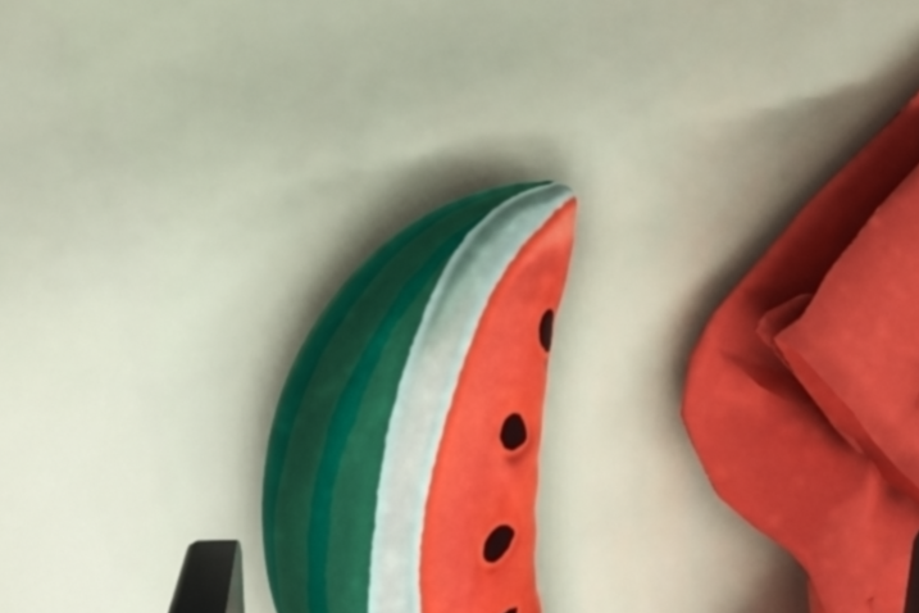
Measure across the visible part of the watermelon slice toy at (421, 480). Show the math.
Actual size ~ 5.4 cm
Opposite edges: (262, 478), (538, 483)
Apparent size = sqrt((538 - 262)**2 + (483 - 478)**2) = 276 px
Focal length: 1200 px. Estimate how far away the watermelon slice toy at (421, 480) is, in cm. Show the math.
Distance = focal length * actual size / apparent size = 1200 * 5.4 / 276 = 23.5 cm
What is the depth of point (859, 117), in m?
0.25
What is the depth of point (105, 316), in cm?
25.5
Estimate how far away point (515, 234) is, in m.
0.22
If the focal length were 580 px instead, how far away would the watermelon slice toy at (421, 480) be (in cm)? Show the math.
Distance = focal length * actual size / apparent size = 580 * 5.4 / 276 = 11.3 cm
